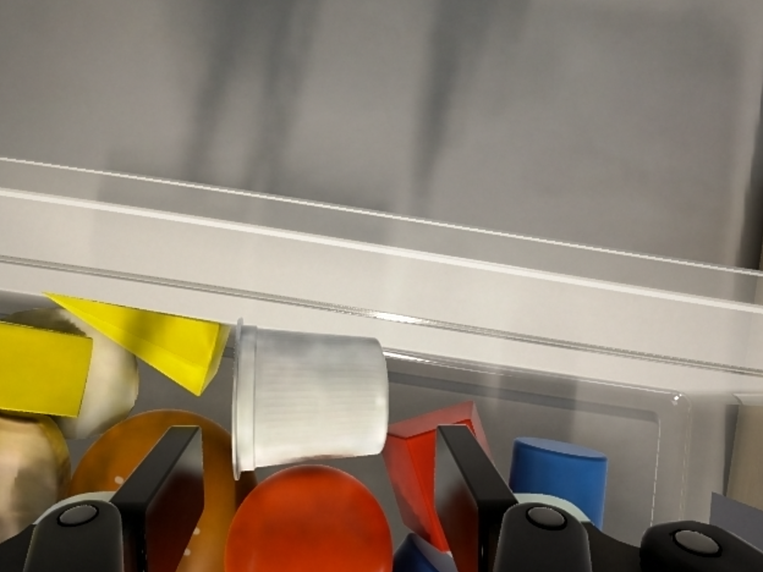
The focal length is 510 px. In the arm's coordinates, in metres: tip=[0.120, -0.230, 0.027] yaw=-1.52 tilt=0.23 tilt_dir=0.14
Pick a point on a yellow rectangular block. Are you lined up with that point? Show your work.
Yellow rectangular block: pixel (18, 380)
Going straight down, the gripper lands at: (324, 438)
Gap right in the picture ≈ -0.107 m
Gap up in the picture ≈ 0.014 m
Picture right, in the arm's axes = (cos(yaw), sin(yaw)) = (cos(-1.52), sin(-1.52)) = (0.051, -0.999)
Picture up, in the arm's axes = (-sin(yaw), cos(yaw)) = (0.999, 0.051)
Move = gap right * picture right + gap up * picture up = -0.107 * (0.051, -0.999) + 0.014 * (0.999, 0.051) = (0.009, 0.108) m
Target = tip + move = (0.120, -0.230) + (0.009, 0.108) = (0.129, -0.122) m
Length of the move = sqrt(0.009^2 + 0.108^2) = 0.108 m
Lined up (within 0.02 m)? 0.108 >= 0.02, so no
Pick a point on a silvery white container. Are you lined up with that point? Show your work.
Silvery white container: pixel (334, 385)
Going straight down, the gripper lands at: (324, 438)
Gap right in the picture ≈ 0.003 m
Gap up in the picture ≈ 0.015 m
Picture right, in the arm's axes = (cos(yaw), sin(yaw)) = (cos(-1.52), sin(-1.52)) = (0.051, -0.999)
Picture up, in the arm's axes = (-sin(yaw), cos(yaw)) = (0.999, 0.051)
Move = gap right * picture right + gap up * picture up = 0.003 * (0.051, -0.999) + 0.015 * (0.999, 0.051) = (0.015, -0.002) m
Target = tip + move = (0.120, -0.230) + (0.015, -0.002) = (0.135, -0.232) m
Length of the move = sqrt(0.015^2 + (-0.002)^2) = 0.015 m
Lined up (within 0.02 m)? 0.015 < 0.02, so yes
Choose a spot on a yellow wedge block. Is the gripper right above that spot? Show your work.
Yellow wedge block: pixel (160, 340)
Going straight down, the gripper lands at: (324, 438)
Gap right in the picture ≈ -0.053 m
Gap up in the picture ≈ 0.028 m
Picture right, in the arm's axes = (cos(yaw), sin(yaw)) = (cos(-1.52), sin(-1.52)) = (0.051, -0.999)
Picture up, in the arm's axes = (-sin(yaw), cos(yaw)) = (0.999, 0.051)
Move = gap right * picture right + gap up * picture up = -0.053 * (0.051, -0.999) + 0.028 * (0.999, 0.051) = (0.025, 0.054) m
Target = tip + move = (0.120, -0.230) + (0.025, 0.054) = (0.145, -0.176) m
Length of the move = sqrt(0.025^2 + 0.054^2) = 0.060 m
Lined up (within 0.02 m)? 0.060 >= 0.02, so no
